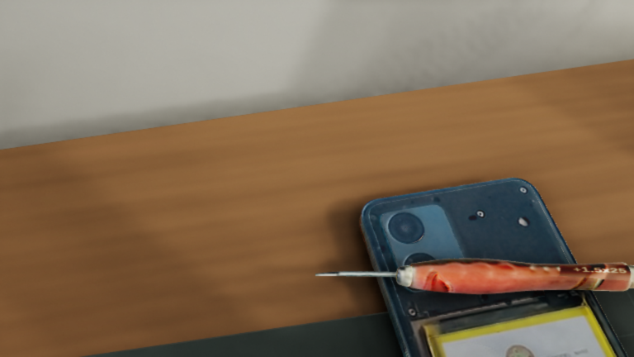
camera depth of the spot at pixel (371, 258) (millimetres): 269
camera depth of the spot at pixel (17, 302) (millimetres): 248
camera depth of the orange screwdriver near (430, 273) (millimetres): 251
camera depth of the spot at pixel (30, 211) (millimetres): 271
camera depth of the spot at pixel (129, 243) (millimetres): 268
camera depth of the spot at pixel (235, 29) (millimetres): 383
